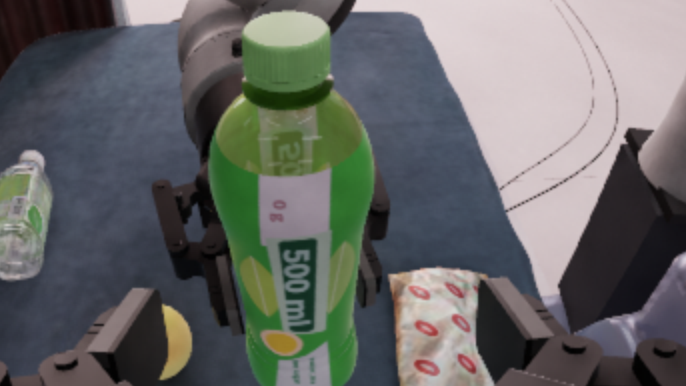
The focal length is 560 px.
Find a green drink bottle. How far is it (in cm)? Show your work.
Pixel: (301, 305)
Opposite edges: (228, 242), (361, 235)
Size in pixels = sqrt((361 - 228)^2 + (242 - 235)^2) = 133 px
Real size: about 5.3 cm
Distance from the camera = focal length * real size / size in pixels = 560 * 5.3 / 133 = 22.3 cm
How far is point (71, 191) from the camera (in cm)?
59.1
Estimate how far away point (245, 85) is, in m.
0.190
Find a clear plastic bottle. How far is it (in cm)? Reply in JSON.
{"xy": [15, 217], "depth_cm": 47.5}
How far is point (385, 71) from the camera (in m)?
0.805
